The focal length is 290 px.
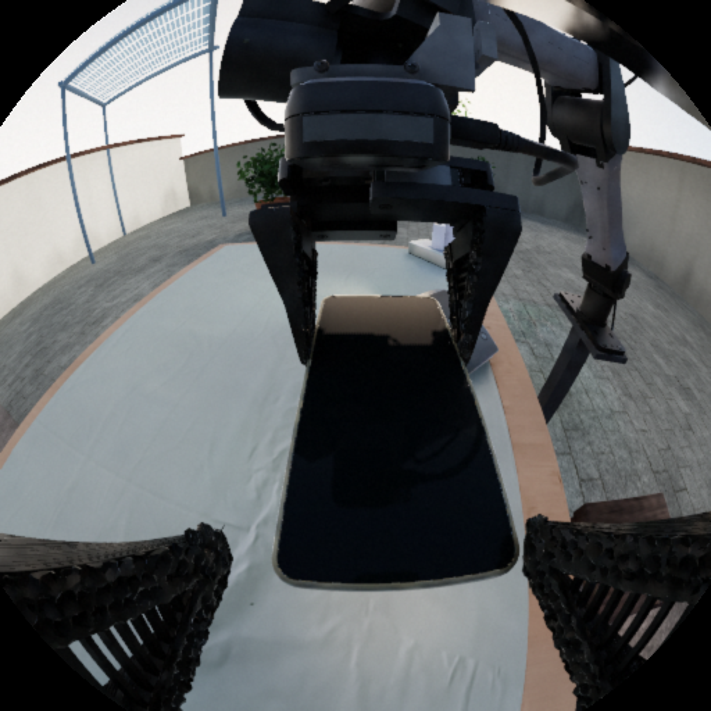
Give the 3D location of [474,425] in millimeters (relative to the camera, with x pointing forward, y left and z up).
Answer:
(109, -48, -28)

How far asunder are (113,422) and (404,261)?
61.0cm

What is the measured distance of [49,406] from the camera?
0.268m

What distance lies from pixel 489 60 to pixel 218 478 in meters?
0.312

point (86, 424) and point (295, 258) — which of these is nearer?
point (295, 258)

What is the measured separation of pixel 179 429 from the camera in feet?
0.871

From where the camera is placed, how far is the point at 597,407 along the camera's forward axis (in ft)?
2.965

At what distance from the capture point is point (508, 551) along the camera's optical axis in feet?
0.223

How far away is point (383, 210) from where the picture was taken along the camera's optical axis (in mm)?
123

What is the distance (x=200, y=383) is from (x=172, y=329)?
167mm

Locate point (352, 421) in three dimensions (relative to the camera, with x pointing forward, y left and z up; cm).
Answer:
(11.3, 0.1, -2.6)

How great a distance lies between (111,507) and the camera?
183 millimetres

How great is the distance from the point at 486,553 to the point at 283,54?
0.751ft

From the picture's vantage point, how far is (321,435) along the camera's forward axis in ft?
0.353

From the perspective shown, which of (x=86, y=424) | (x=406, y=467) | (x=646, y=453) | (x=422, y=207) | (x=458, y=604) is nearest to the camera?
(x=406, y=467)

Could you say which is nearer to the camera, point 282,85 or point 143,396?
point 282,85

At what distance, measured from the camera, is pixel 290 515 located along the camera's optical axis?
0.082 m
